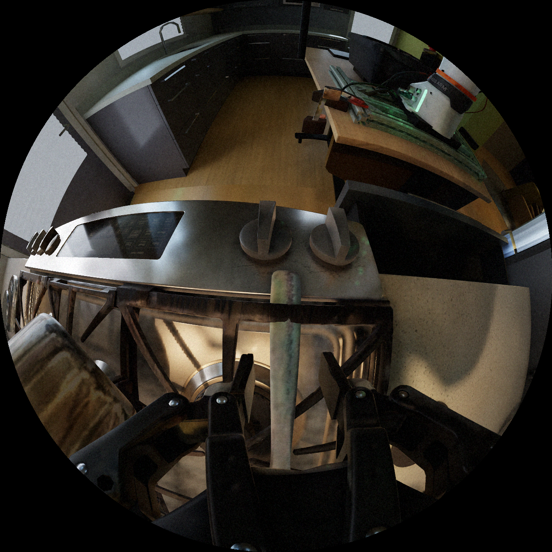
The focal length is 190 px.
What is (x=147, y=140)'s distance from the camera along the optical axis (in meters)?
0.865

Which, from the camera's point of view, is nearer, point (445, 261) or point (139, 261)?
point (139, 261)

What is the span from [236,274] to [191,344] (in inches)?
4.53

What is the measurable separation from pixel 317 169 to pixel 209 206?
4.550ft

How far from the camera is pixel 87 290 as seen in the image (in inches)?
5.77

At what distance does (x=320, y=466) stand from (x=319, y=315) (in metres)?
0.117

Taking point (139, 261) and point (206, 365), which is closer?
point (139, 261)

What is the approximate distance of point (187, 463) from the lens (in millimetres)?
162

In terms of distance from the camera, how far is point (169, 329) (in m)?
0.211

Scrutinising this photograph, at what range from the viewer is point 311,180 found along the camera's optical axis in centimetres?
129.1

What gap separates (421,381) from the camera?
0.547 ft

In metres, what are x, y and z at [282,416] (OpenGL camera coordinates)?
(0.005, -0.109, -0.120)

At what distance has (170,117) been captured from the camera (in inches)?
30.30

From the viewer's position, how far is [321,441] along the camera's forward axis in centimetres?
17.6

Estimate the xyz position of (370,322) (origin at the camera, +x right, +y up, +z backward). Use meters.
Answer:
(0.080, -0.039, -0.144)

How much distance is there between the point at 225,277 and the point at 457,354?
0.333 meters

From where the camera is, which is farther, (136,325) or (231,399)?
(136,325)
